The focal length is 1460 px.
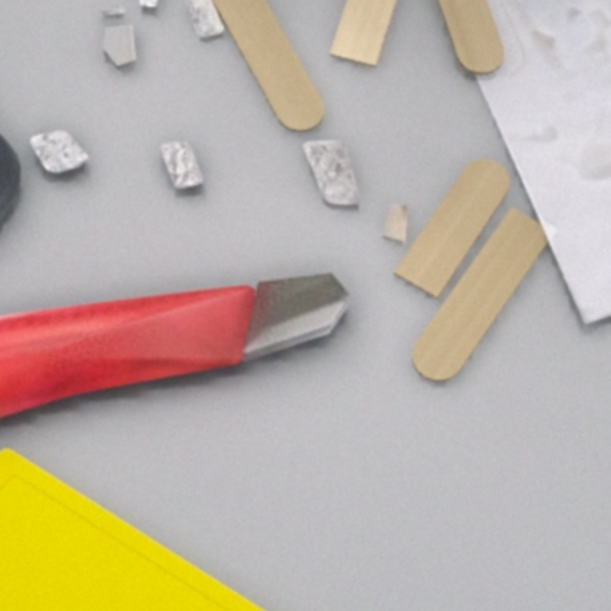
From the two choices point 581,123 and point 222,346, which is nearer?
point 222,346

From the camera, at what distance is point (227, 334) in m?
0.524

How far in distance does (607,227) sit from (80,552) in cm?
22.5

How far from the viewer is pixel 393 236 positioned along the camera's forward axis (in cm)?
54.8

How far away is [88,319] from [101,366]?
0.019m

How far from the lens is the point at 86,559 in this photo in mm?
500

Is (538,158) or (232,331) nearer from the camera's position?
(232,331)

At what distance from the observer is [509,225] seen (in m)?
0.549

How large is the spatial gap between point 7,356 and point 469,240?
17.3 centimetres

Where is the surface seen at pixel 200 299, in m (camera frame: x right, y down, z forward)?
(-0.037, -0.002, 0.527)

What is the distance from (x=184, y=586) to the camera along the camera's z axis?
49.7 centimetres

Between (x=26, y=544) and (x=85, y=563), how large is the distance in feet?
0.069

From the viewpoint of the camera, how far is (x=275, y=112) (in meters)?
0.568

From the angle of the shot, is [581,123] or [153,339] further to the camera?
[581,123]

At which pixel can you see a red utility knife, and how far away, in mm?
(3, 362), 513 mm

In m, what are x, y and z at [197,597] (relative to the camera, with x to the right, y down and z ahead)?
(-0.036, 0.098, 0.495)

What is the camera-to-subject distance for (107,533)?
50.4 cm

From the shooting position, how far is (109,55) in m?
0.577
